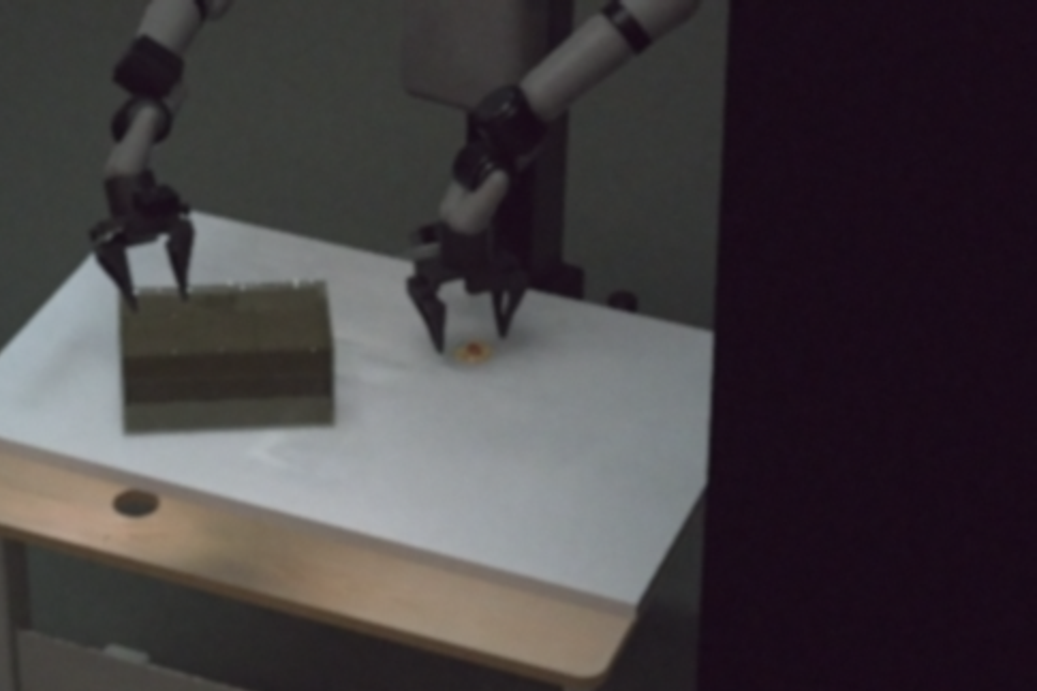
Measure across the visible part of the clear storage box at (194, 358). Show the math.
Actual size ~ 22.8 cm
Edge pixels: (119, 362), (335, 353)
Apparent size = sqrt((335 - 119)**2 + (362 - 353)**2) = 216 px
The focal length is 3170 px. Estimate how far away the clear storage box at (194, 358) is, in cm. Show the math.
Distance = focal length * actual size / apparent size = 3170 * 22.8 / 216 = 334.6 cm
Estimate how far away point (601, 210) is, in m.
4.882
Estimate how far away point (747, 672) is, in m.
2.007
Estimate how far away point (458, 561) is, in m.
3.234
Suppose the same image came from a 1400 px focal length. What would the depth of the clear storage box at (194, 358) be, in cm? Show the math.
Distance = focal length * actual size / apparent size = 1400 * 22.8 / 216 = 147.8 cm
